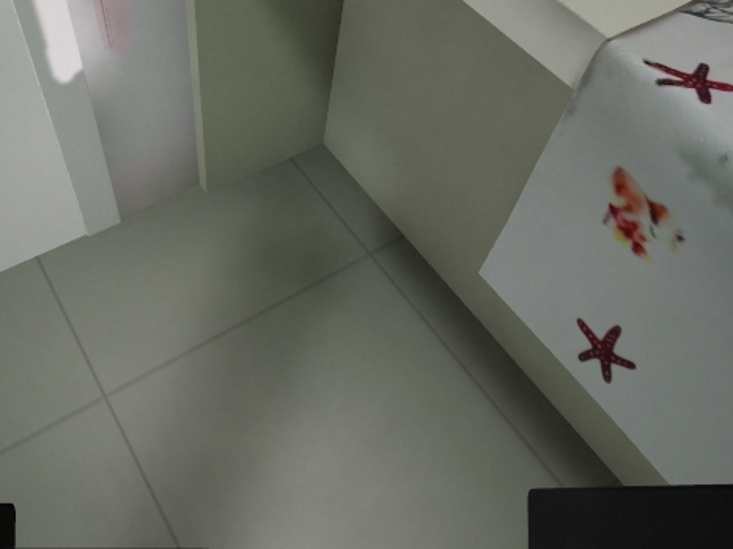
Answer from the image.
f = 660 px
(1) What planar nudge makes the fingers point straight at the spot at x=633, y=280? Use inches. Round it.
Solution: right: 7, up: 1
(2) I'm teleoperating. How do I nudge the gripper in its own frame to get to the spot at x=732, y=219? Use inches. Round it.
Solution: right: 7, up: 2, forward: 6
(3) Compute the displacement from the fingertips to the spot at x=703, y=81 in the end-effector frame. Use inches. Round it.
Solution: right: 7, up: 5, forward: 7
(4) 20 inches forward along the gripper axis — would that still leave it short of the spot at x=633, y=280? Return a boolean.
Solution: False
